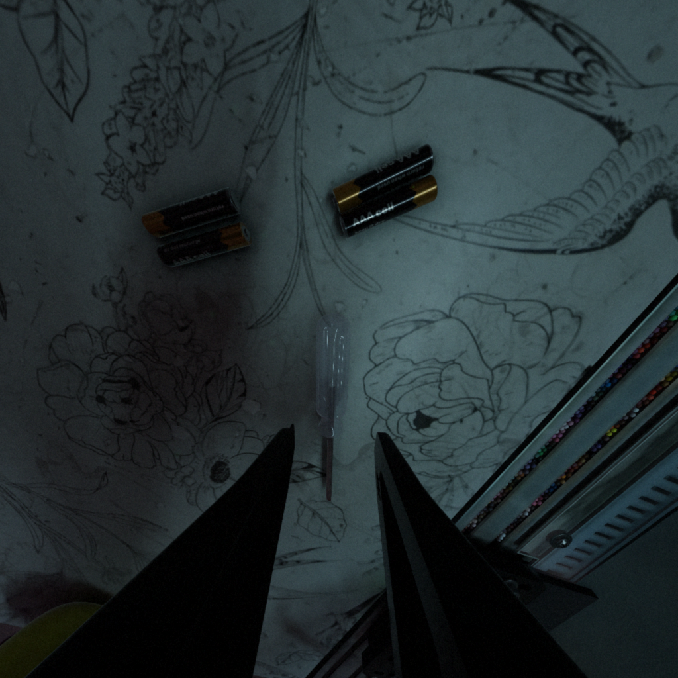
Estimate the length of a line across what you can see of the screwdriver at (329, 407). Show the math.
Real size ≈ 1.8 cm
Edge pixels: (315, 407), (346, 407)
Size in pixels = 346 − 315 = 31 px
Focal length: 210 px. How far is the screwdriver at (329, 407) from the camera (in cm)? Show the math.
Depth = focal length × real size ÷ size in pixels = 210 × 1.8 ÷ 31 = 12.2 cm
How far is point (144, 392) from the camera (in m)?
0.136
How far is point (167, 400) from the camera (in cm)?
13.8
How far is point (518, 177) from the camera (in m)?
0.097
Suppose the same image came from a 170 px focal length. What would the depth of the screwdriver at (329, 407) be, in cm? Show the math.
Depth = focal length × real size ÷ size in pixels = 170 × 1.8 ÷ 31 = 9.9 cm
